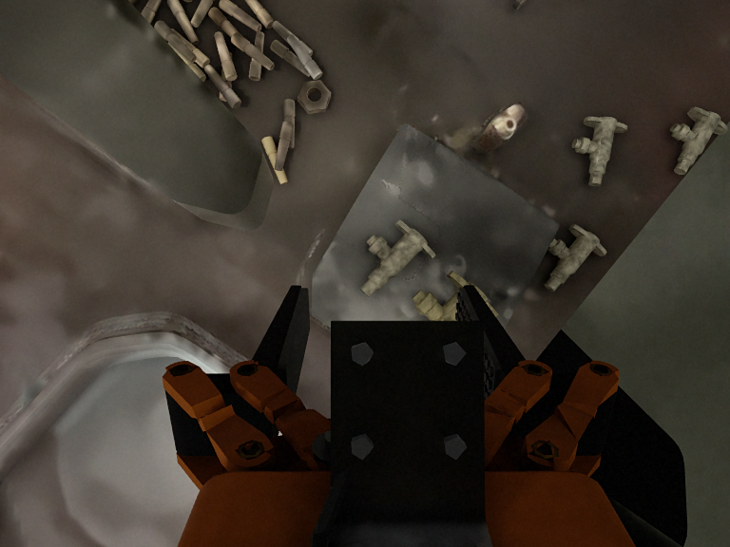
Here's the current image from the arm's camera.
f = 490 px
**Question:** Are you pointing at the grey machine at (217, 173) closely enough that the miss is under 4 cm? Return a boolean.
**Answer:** false

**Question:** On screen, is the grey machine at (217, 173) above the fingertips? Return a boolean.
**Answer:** true

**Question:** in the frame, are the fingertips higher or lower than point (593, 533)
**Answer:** higher

